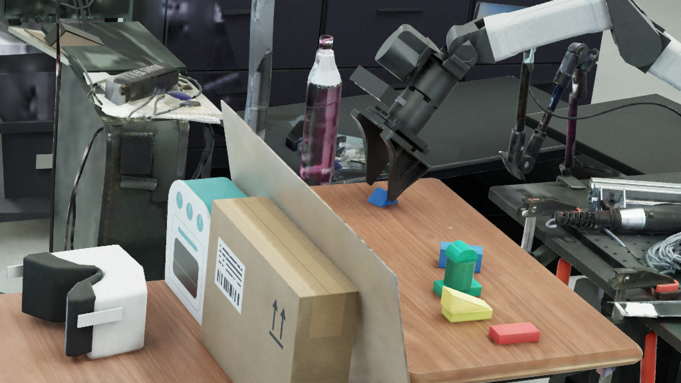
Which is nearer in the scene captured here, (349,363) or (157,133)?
(349,363)

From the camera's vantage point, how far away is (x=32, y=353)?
240.6 centimetres

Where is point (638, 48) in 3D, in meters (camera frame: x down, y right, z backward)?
(-0.209, 0.437, -2.571)

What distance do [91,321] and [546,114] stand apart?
86.0 cm

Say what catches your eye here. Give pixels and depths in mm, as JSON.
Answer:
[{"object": "blue triangular block", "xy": [380, 197], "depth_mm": 2663}, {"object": "coiled grey cable", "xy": [673, 245], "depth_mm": 2609}, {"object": "carton", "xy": [304, 333], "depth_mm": 2182}, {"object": "white viewer", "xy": [91, 298], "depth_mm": 2364}, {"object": "yellow triangular block", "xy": [463, 304], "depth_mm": 2305}]

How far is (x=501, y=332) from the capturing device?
7.439ft

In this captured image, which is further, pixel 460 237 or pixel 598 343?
pixel 460 237

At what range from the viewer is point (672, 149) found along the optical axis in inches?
131.71

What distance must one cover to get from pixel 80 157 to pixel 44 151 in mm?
446

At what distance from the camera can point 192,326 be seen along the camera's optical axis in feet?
8.312

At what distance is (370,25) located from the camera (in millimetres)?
4215

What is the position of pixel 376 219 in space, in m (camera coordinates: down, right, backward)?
(0.042, 0.053, -2.610)

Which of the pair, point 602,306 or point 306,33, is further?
point 306,33

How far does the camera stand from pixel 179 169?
3.606 metres

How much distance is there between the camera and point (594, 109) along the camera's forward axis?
3522mm

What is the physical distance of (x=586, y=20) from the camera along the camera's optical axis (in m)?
2.575

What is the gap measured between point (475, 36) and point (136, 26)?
1627 millimetres

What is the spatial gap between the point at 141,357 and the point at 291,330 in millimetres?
327
